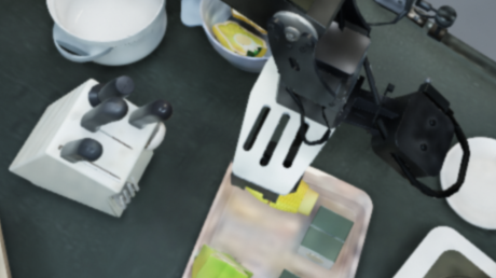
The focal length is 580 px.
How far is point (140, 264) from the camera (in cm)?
54.5
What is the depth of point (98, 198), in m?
0.509
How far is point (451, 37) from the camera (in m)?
0.680
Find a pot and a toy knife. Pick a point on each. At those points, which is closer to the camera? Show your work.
Pot: at (102, 15), depth ~ 63.8 cm
Toy knife: at (138, 121), depth ~ 46.0 cm
Depths: 46.0 < 63.8
Closer to the camera: toy knife
